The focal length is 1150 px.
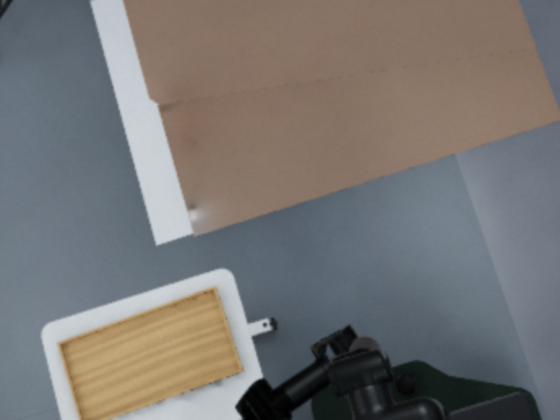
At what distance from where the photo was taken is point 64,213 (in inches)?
168.28

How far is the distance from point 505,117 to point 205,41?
1158 millimetres

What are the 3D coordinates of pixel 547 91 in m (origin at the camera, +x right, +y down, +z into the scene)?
(0.967, -0.428, 4.124)

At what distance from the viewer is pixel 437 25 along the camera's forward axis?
422.7 centimetres

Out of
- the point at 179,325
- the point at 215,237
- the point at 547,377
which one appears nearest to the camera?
the point at 179,325

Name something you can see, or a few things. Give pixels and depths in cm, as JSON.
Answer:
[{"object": "wooden tray", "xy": [106, 367], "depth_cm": 332.2}]

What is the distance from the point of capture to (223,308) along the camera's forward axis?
331.1cm

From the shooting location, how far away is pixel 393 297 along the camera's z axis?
4051 mm

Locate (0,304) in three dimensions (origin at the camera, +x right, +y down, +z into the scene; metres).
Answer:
(-1.028, 0.347, 4.235)

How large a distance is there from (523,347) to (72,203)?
1720mm

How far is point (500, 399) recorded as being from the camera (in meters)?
2.500

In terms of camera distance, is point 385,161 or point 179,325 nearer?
point 179,325

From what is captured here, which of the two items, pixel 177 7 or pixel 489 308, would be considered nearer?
pixel 489 308

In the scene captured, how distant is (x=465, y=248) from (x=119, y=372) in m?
1.379

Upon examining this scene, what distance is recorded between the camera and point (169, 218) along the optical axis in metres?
4.216

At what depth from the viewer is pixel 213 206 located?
4200 millimetres

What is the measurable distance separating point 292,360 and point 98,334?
92.6 cm

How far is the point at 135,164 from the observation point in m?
4.275
